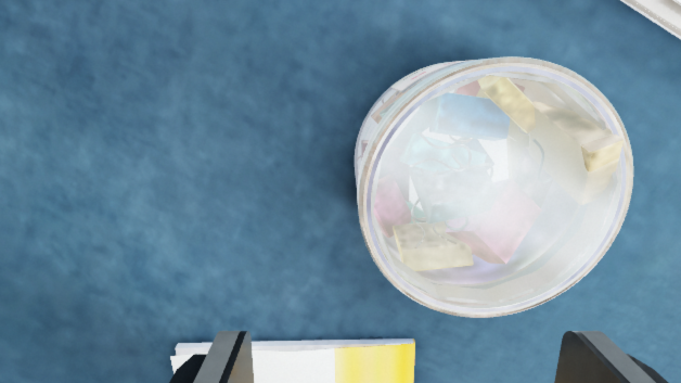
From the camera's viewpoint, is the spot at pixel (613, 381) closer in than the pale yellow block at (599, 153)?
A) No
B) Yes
B
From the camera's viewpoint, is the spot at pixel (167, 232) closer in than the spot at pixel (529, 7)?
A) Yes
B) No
B
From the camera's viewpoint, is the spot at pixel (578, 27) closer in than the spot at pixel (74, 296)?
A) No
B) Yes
B
